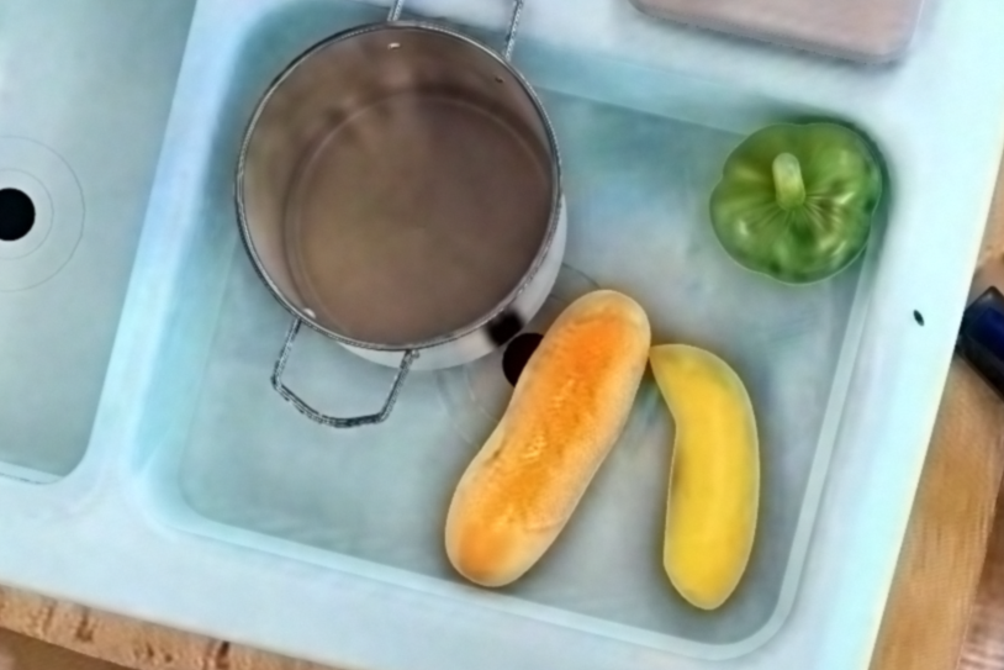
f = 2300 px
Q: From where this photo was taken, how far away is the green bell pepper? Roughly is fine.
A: From the lens, the green bell pepper is about 65 centimetres away.
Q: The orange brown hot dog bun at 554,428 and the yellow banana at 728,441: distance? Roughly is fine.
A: The real-world distance between the orange brown hot dog bun at 554,428 and the yellow banana at 728,441 is approximately 5 centimetres.
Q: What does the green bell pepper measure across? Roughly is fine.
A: To fit around the green bell pepper, the fingers should spread 4 centimetres.
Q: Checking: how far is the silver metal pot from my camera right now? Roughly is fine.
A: The depth of the silver metal pot is 72 centimetres.
